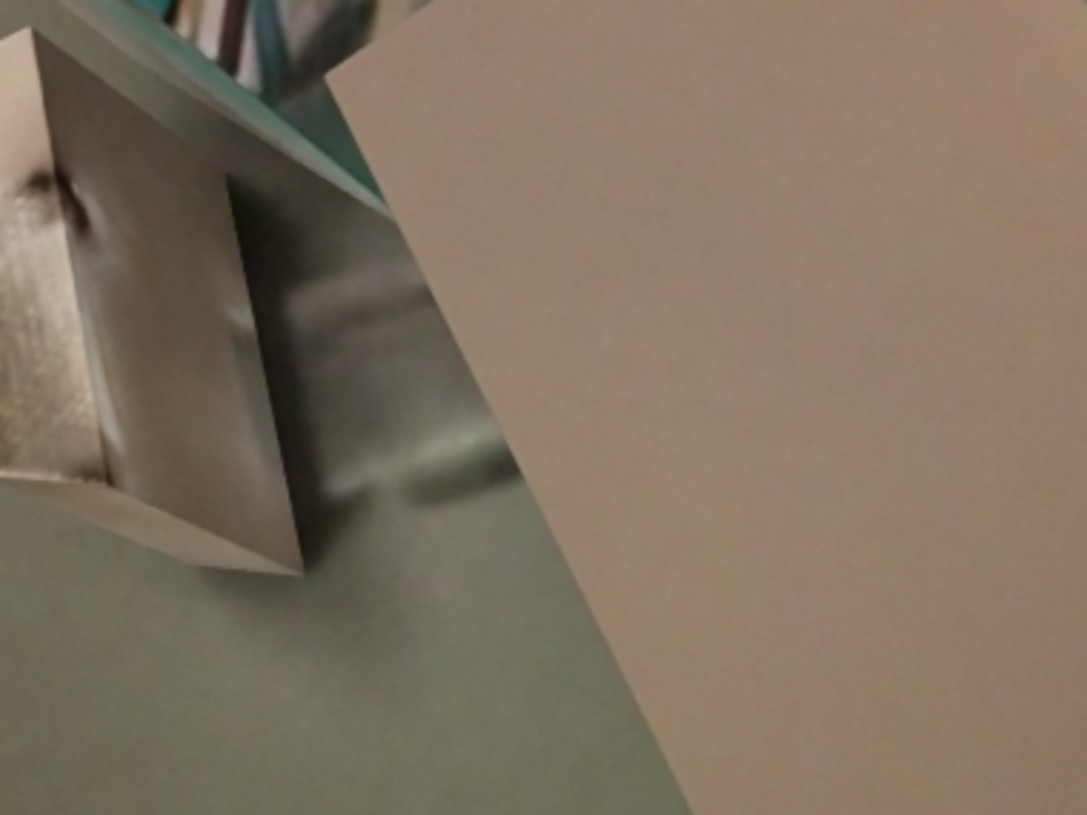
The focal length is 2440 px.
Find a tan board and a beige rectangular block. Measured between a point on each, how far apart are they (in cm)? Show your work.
Tan board: pixel (1016, 607), depth ≈ 34.0 cm
Beige rectangular block: pixel (118, 393), depth ≈ 43.7 cm
Offset across the image ≈ 15.1 cm
Depth offset = 43.7 - 34.0 = 9.7 cm
Straight-line distance = √(offset across the image² + depth offset²) = √(15.1² + 9.7²) = 17.9 cm
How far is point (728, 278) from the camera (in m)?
0.37
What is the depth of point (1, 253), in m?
0.44
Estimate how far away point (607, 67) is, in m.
0.39
